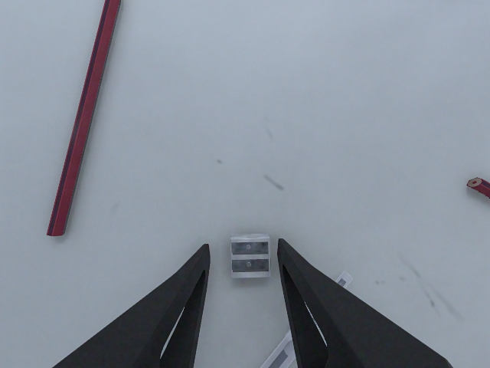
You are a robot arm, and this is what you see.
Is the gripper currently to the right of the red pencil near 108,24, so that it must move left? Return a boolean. True
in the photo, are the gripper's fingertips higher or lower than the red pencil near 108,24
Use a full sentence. In the photo, the gripper's fingertips appear lower than the red pencil near 108,24.
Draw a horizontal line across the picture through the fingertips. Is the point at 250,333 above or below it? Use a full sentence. The point at 250,333 appears below the fingertips in the picture.
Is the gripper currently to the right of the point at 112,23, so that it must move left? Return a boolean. True
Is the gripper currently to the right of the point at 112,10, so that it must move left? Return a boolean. True
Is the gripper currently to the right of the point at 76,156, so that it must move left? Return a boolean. True
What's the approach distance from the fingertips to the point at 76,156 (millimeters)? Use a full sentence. The fingertips would draw level with the point at 76,156 after a forward move of 32 millimeters.
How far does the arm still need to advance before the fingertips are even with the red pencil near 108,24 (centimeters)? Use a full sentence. The red pencil near 108,24 lies ahead of the gripper tips, along the gripper axis, by 7.6 centimeters.
